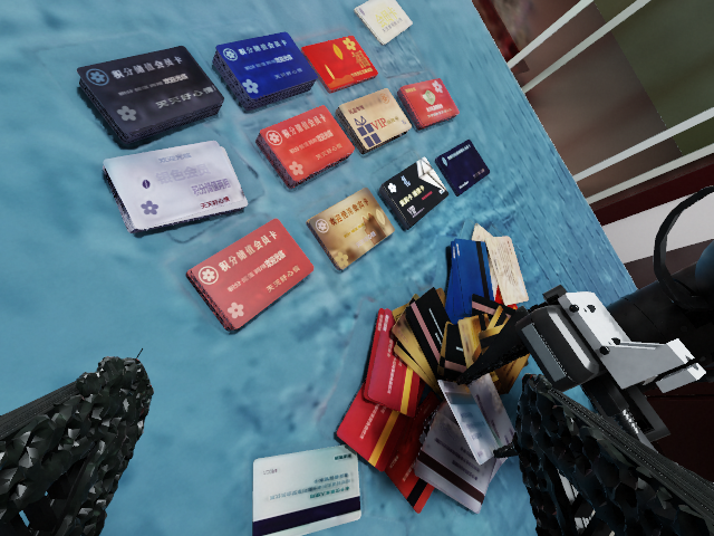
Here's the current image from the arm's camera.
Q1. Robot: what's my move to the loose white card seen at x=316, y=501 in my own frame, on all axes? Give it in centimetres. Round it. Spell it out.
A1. Left: two centimetres / down: twenty-two centimetres / forward: ten centimetres.

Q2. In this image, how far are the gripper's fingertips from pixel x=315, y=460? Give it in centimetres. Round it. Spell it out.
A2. Twenty-three centimetres.

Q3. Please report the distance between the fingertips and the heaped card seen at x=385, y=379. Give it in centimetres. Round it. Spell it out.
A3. Twenty-five centimetres.

